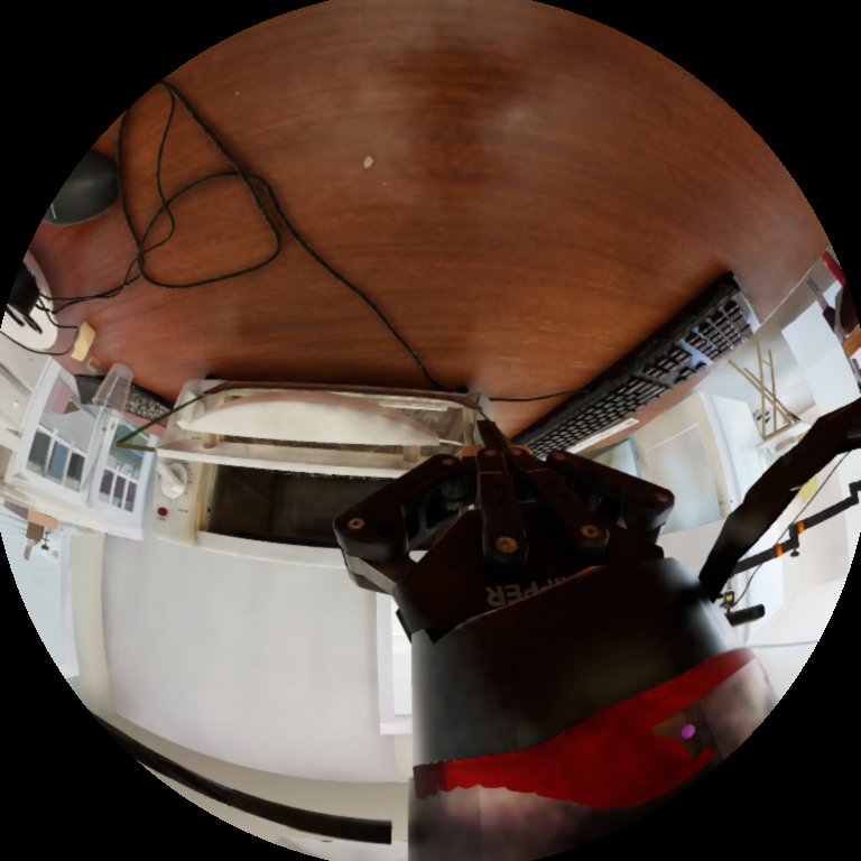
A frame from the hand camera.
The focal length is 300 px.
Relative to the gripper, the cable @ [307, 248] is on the left.
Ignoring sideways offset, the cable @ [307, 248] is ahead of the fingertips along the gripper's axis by six centimetres.
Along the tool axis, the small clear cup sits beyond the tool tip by ten centimetres.
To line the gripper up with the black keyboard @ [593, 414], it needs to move twenty centimetres right.
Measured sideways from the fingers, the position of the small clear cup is forty-four centimetres left.
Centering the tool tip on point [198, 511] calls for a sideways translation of twenty-six centimetres left.
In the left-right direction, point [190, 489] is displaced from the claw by twenty-seven centimetres left.
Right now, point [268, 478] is thirty-nine centimetres from the gripper tips.
